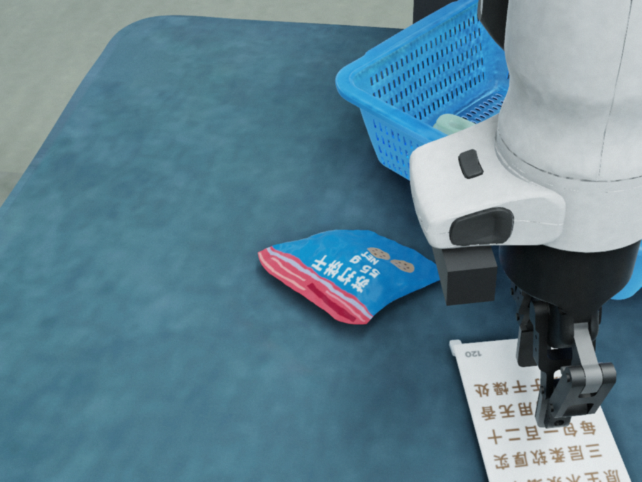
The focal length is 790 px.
Question: How far back from the lens is the surface at x=229, y=357?
a) 63.8 cm
b) 136.9 cm
Answer: a

Question: Let me know the depth of the blue basket near x=495, y=85.
a) 88.1 cm
b) 60.6 cm
Answer: a

Question: How far is the surface at x=215, y=435 from where the picture was taken?
a) 592.8 cm
b) 126.9 cm
c) 58.7 cm
d) 274.3 cm
Answer: c

Question: How distant is the surface at x=229, y=357 from the surface at x=549, y=299?
a) 29.1 cm
b) 46.3 cm
Answer: a

Question: distance from camera to the surface at x=424, y=138?
a) 46.9 cm
b) 33.3 cm
c) 66.2 cm
Answer: c

